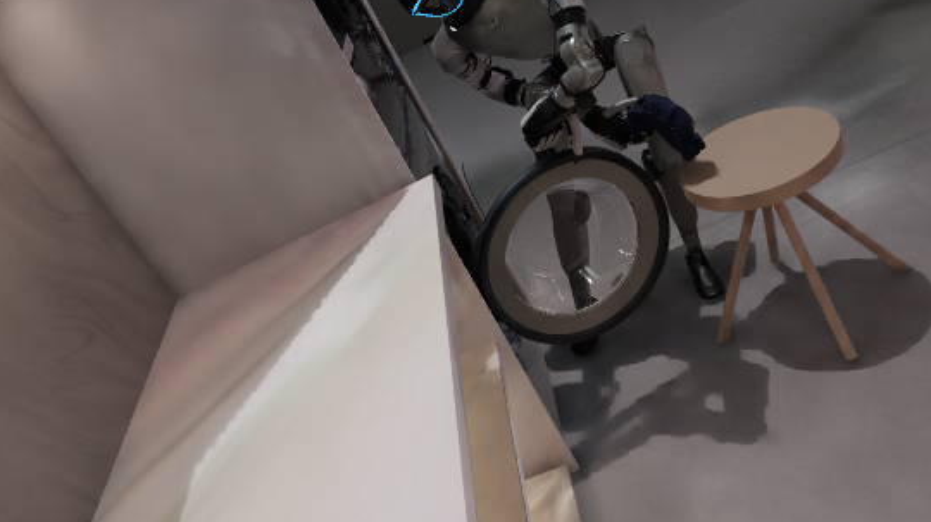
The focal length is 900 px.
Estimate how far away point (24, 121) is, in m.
1.62
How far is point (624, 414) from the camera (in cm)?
218.9
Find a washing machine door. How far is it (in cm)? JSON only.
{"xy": [531, 243], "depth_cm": 193.1}
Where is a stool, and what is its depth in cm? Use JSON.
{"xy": [721, 180], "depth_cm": 194.2}
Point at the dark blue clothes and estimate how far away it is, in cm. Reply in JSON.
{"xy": [656, 109], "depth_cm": 194.4}
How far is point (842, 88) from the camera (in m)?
2.86
